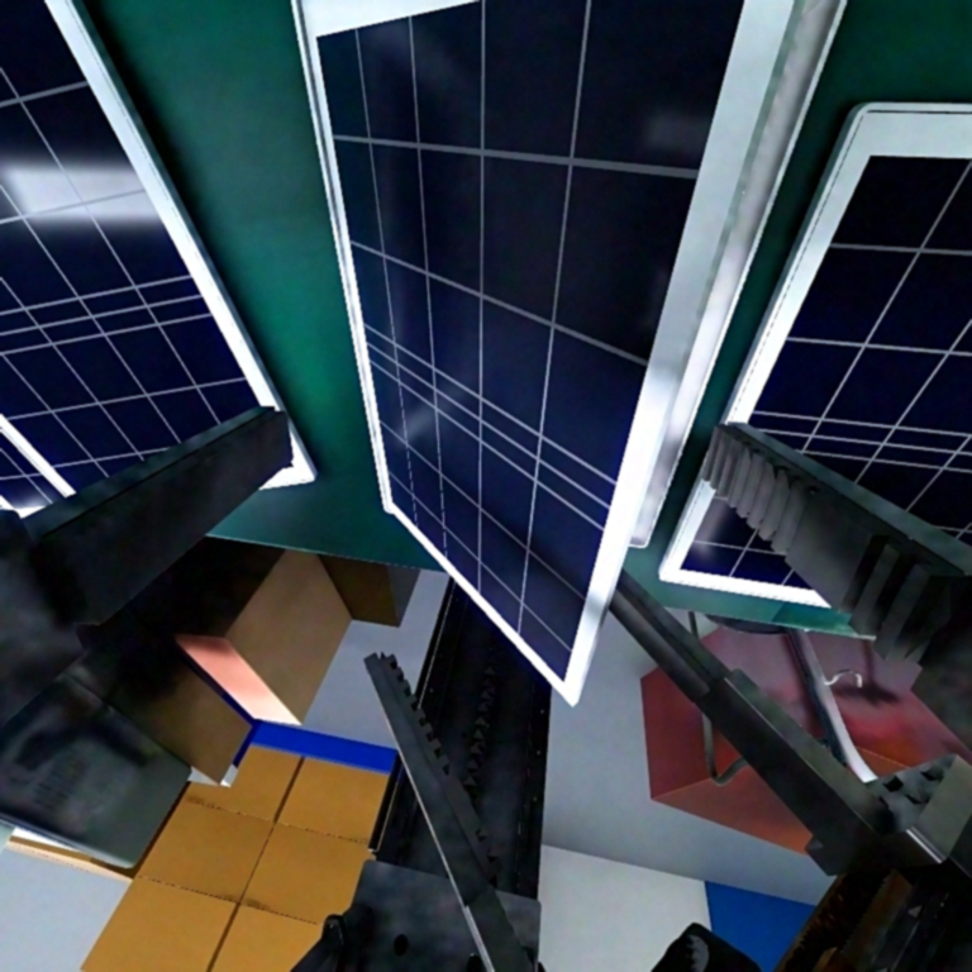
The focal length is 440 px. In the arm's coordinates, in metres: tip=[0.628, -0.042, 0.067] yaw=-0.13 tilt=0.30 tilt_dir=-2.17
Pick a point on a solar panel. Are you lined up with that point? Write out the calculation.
Solar panel: pixel (509, 141)
Going straight down, the gripper lands at: (518, 367)
Error right in the image ≈ -0.006 m
Error up in the image ≈ 0.052 m
Image right, in the arm's axes = (cos(yaw), sin(yaw)) = (cos(-0.13), sin(-0.13)) = (0.992, -0.130)
Image up, in the arm's axes = (-sin(yaw), cos(yaw)) = (0.130, 0.992)
Move = error right × image right + error up × image up = -0.006 × (0.992, -0.130) + 0.052 × (0.130, 0.992) = (0.001, 0.052) m
Target = tip + move = (0.628, -0.042) + (0.001, 0.052) = (0.629, 0.010) m
Length of the move = √(0.001² + 0.052²) = 0.052 m
Lined up (within 0.02 m)? 0.052 ≥ 0.02, so no
